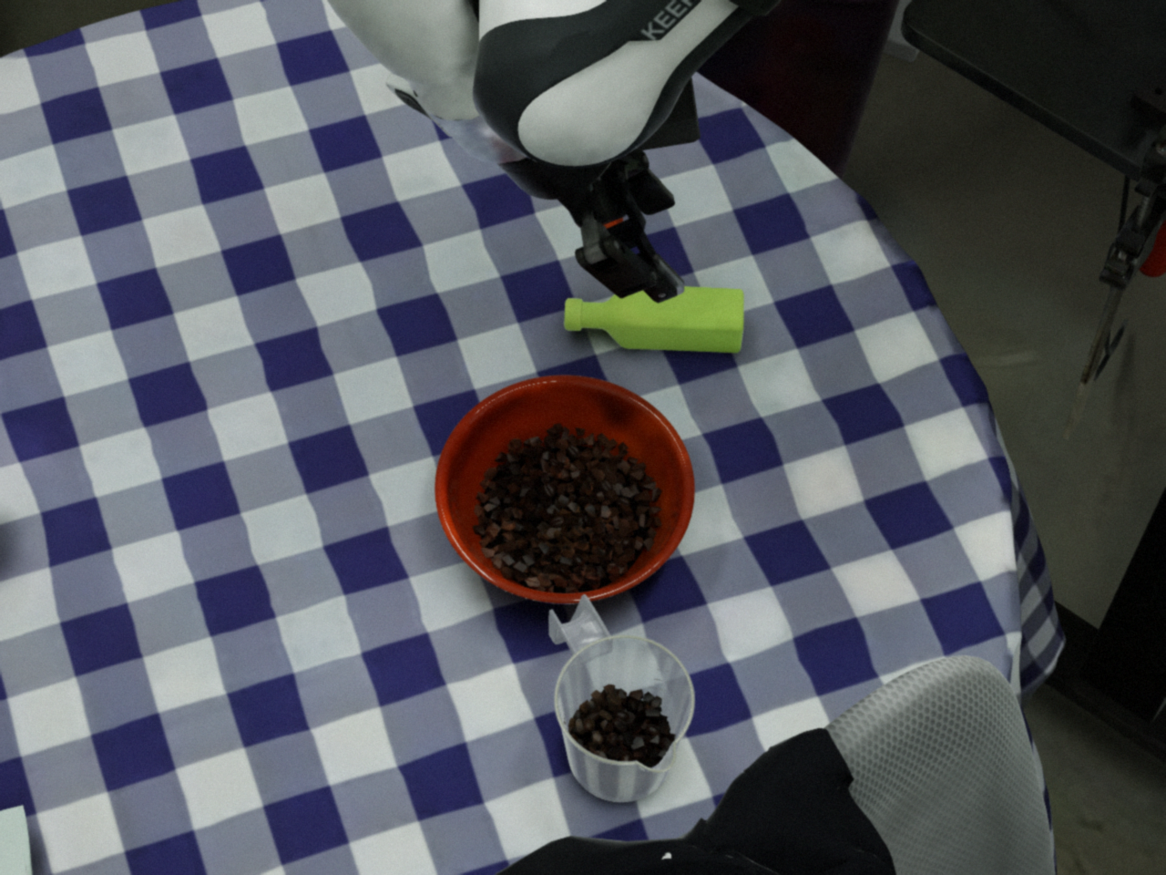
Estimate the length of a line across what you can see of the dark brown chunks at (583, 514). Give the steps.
Actual size ≈ 11.5 cm
Opposite edges: (484, 491), (656, 532)
Apparent size = √((656 - 484)² + (532 - 491)²) = 177 px
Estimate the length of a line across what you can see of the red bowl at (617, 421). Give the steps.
Actual size ≈ 16.4 cm
Opposite edges: (434, 489), (695, 489)
Apparent size = 695 - 434 = 261 px
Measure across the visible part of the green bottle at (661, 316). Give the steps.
Actual size ≈ 12.0 cm
Opposite edges: (564, 313), (743, 320)
Apparent size = √((743 - 564)² + (320 - 313)²) = 179 px
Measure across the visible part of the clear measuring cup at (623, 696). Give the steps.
Actual size ≈ 8.3 cm
Opposite edges: (553, 701), (693, 692)
Apparent size = √((693 - 553)² + (701 - 692)²) = 140 px
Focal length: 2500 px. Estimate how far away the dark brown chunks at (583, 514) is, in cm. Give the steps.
Distance from the camera = focal length · actual size / apparent size = 2500 · 11.5 / 177 = 162.4 cm
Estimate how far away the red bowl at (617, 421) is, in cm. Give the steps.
Distance from the camera = focal length · actual size / apparent size = 2500 · 16.4 / 261 = 157.1 cm
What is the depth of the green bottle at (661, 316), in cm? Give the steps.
Distance from the camera = focal length · actual size / apparent size = 2500 · 12.0 / 179 = 167.6 cm
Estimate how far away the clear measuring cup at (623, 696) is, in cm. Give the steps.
Distance from the camera = focal length · actual size / apparent size = 2500 · 8.3 / 140 = 148.2 cm
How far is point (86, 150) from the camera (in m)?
1.771
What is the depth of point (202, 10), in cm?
183.6
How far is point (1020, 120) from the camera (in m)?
2.723
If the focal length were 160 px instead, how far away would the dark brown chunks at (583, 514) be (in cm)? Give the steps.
Distance from the camera = focal length · actual size / apparent size = 160 · 11.5 / 177 = 10.4 cm
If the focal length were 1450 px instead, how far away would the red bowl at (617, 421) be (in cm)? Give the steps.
Distance from the camera = focal length · actual size / apparent size = 1450 · 16.4 / 261 = 91.1 cm
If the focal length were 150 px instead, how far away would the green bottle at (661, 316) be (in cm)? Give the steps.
Distance from the camera = focal length · actual size / apparent size = 150 · 12.0 / 179 = 10.1 cm
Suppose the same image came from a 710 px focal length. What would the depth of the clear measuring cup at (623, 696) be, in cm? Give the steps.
Distance from the camera = focal length · actual size / apparent size = 710 · 8.3 / 140 = 42.1 cm
